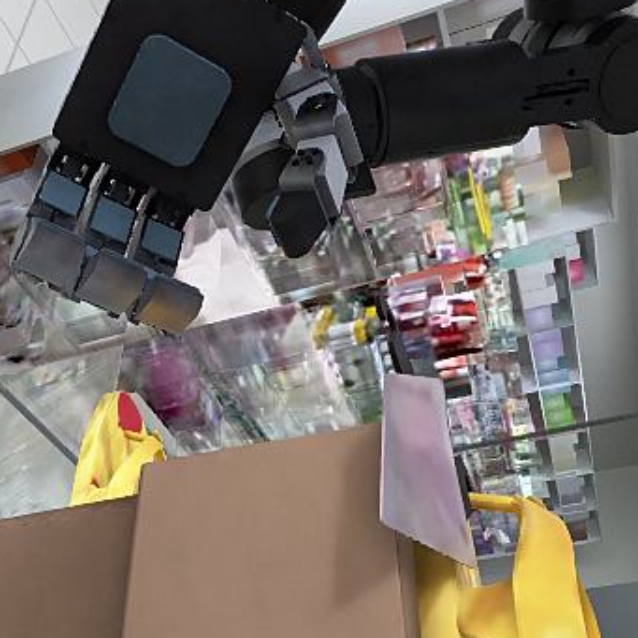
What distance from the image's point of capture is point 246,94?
46.7 centimetres

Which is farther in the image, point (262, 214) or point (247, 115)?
point (262, 214)

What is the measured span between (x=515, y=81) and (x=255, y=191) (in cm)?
22.1

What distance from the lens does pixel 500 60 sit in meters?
0.629

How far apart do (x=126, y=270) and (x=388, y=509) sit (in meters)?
0.254

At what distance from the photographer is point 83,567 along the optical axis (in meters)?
0.197

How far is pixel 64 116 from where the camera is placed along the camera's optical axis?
1.482 feet

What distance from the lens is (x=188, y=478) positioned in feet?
0.655

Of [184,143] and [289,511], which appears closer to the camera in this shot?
[289,511]

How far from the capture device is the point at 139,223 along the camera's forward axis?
1.643 feet

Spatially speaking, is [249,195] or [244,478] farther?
[249,195]

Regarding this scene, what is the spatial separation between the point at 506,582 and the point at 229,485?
0.068m

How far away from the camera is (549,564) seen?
0.577 feet

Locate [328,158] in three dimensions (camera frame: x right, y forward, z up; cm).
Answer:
(0.4, 41.7, 8.1)

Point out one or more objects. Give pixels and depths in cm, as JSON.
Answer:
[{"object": "yellow sandal", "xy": [536, 599], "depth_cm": 16.8}, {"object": "pale pink tag", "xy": [421, 435], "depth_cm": 18.8}]

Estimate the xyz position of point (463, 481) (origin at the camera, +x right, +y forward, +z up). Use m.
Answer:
(0.041, 0.231, -0.046)

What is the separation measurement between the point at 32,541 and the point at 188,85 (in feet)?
1.019

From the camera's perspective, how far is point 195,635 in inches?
6.77
